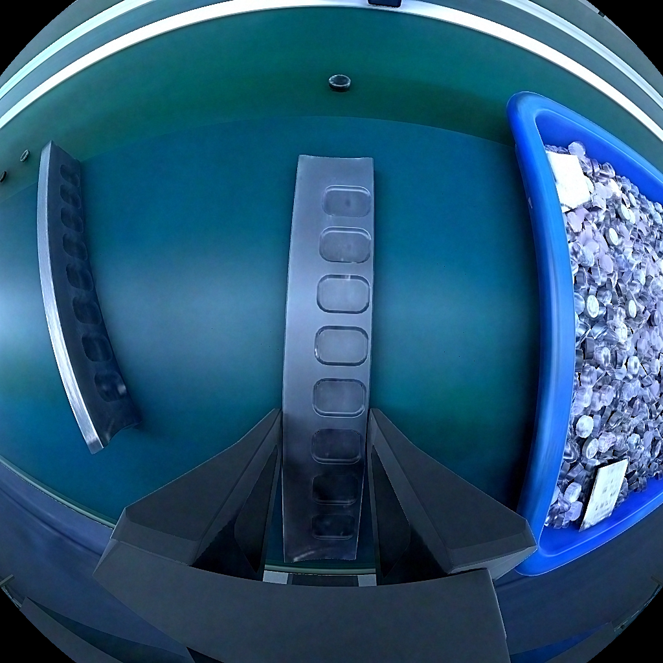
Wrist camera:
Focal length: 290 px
camera to the blue plastic tray at pixel (x=537, y=115) distance pls
96 mm

the depth at pixel (x=181, y=122)?
124 mm

Tell me how far into the scene the grey slotted plate at pixel (x=333, y=378) sits, measured from the camera.
108 mm

Now determine: the white paper slip at pixel (x=606, y=487) or pixel (x=102, y=512), which is farther from the camera?
pixel (x=102, y=512)

Taking 50 mm as the threshold, is pixel (x=317, y=191) beyond it from the camera?
yes

What distance separates pixel (x=392, y=548) from the camera?
74 mm

